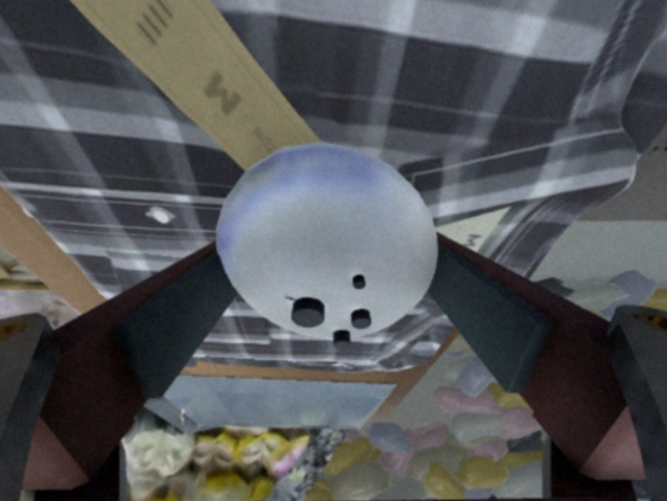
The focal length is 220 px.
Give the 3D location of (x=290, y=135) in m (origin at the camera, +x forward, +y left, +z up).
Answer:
(0.103, 0.020, 0.053)

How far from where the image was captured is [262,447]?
0.979 m

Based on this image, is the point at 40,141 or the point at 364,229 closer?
the point at 364,229

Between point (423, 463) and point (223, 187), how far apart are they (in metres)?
1.609

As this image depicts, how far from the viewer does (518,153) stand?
11.0 centimetres

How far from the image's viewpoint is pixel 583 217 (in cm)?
59.5

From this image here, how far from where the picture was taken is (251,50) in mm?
84

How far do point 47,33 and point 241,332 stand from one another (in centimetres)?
20.8

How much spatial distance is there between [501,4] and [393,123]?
0.047 metres

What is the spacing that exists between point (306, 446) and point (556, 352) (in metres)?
1.273

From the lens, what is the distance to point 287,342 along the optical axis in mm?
227

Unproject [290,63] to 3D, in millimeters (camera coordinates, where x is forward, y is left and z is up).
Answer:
(86, 17, 72)

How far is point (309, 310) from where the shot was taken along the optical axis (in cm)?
7.3

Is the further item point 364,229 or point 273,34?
point 273,34

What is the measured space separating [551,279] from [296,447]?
162.7 centimetres

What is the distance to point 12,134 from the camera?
104 millimetres

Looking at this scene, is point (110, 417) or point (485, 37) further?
point (485, 37)

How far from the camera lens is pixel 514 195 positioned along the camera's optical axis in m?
0.124

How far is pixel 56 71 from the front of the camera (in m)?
0.090

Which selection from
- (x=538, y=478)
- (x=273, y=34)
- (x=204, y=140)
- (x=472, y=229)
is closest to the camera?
(x=273, y=34)

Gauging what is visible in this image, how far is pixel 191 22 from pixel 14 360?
10.7 cm

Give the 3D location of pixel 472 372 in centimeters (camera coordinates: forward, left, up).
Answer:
(113.3, -72.9, -64.3)

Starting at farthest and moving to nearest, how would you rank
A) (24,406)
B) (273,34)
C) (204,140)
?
(204,140), (273,34), (24,406)
